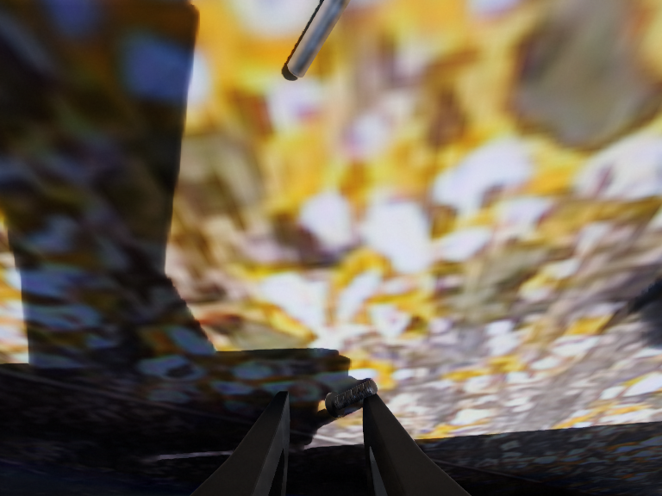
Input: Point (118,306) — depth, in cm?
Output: 6.9 centimeters
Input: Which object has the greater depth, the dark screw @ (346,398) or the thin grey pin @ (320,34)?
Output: The dark screw
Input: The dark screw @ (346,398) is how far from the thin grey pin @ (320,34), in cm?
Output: 8.9 centimeters
